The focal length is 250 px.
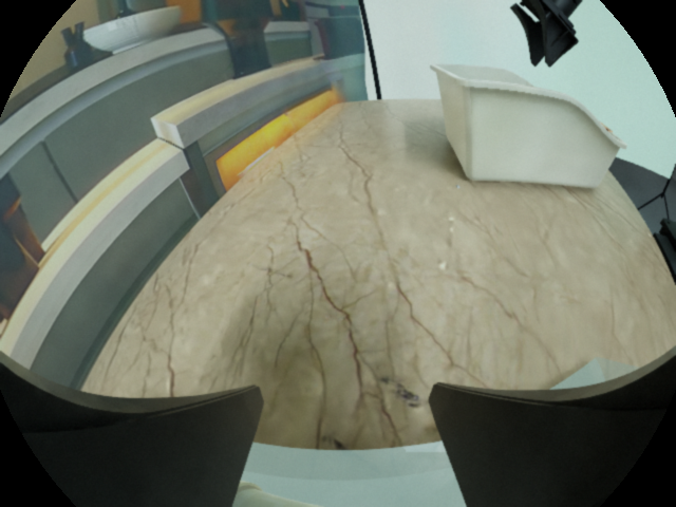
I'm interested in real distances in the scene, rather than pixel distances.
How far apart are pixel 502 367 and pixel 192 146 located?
44.4cm

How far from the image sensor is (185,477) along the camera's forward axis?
3.2 cm

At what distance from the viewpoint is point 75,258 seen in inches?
6.79

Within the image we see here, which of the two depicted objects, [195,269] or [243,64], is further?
[243,64]

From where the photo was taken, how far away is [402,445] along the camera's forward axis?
0.12m

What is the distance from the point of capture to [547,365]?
124 millimetres

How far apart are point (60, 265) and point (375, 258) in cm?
34.9

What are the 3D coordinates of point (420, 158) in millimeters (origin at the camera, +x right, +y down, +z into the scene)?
(125, -142, 346)

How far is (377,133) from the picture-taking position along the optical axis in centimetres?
44.7

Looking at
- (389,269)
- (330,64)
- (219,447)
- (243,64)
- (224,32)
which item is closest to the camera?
(219,447)

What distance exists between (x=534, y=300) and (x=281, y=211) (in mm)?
300

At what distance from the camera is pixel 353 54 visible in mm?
768

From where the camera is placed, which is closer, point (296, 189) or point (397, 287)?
point (397, 287)

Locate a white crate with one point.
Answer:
(534, 144)

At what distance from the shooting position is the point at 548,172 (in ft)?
0.77

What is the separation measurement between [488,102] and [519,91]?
0.04 metres

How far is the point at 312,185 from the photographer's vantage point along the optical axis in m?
0.35

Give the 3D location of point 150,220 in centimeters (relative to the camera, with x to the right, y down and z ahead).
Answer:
(-25.6, -4.5, 27.4)
